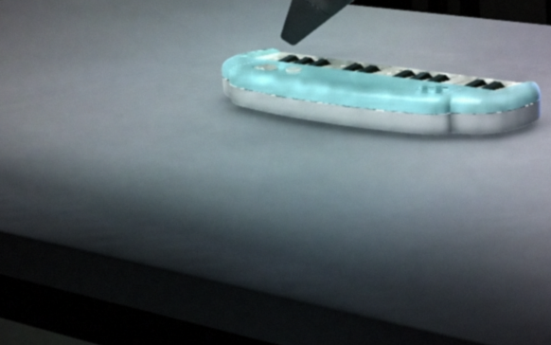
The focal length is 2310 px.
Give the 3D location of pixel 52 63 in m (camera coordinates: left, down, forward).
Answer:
(0.164, -0.080, 1.698)

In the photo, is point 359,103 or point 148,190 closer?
point 148,190

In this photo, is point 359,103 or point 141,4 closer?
point 359,103

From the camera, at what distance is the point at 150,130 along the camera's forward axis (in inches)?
57.56

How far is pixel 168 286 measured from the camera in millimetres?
1155

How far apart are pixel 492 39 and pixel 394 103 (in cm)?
29.7

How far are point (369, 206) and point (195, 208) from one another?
0.10 meters

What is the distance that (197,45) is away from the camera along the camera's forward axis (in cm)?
172.9

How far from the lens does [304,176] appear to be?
1318mm

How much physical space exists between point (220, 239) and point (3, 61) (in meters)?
0.56

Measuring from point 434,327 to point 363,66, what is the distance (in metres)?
0.48

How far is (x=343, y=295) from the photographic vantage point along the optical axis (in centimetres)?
109.2

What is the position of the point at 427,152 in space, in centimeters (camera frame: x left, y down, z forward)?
(-8.9, -1.2, 135.6)

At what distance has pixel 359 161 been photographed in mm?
1345

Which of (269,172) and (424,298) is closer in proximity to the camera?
(424,298)

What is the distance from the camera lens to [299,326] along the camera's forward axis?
1.09 meters

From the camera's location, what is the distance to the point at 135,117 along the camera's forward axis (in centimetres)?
150.3
